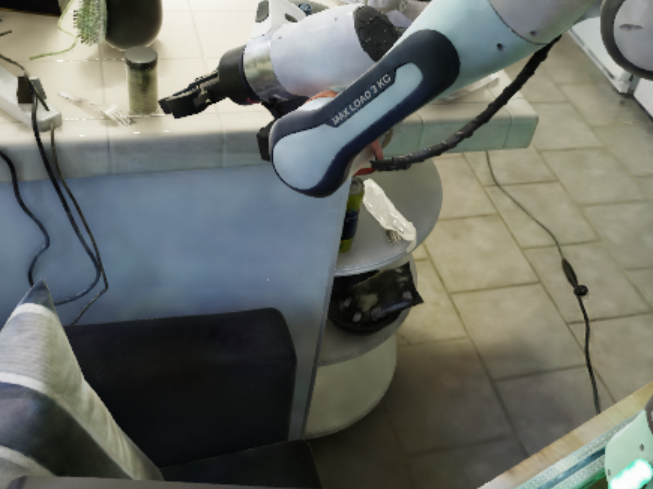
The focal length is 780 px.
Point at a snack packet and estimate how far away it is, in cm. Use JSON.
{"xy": [355, 302], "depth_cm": 163.3}
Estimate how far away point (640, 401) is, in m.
1.127
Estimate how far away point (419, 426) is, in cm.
188.9
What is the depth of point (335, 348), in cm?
158.3
